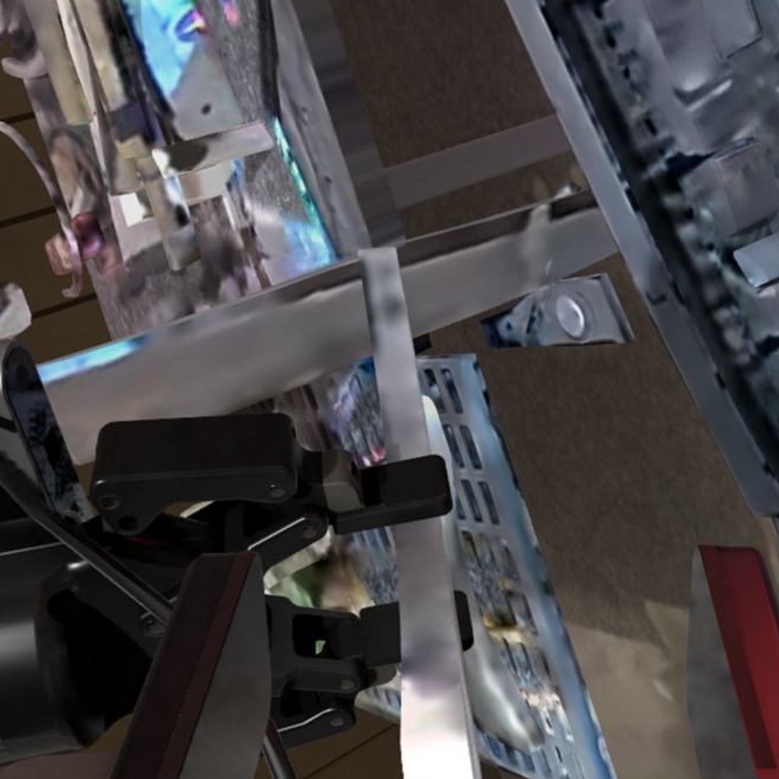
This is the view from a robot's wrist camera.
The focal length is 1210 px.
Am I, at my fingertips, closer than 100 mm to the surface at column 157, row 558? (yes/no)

no

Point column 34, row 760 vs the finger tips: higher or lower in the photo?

lower

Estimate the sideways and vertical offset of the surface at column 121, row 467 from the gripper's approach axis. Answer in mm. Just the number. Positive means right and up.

-109, -97

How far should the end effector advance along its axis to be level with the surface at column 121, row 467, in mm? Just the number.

194

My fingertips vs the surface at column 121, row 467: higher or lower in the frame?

lower

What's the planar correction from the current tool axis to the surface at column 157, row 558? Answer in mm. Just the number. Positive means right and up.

-104, -133

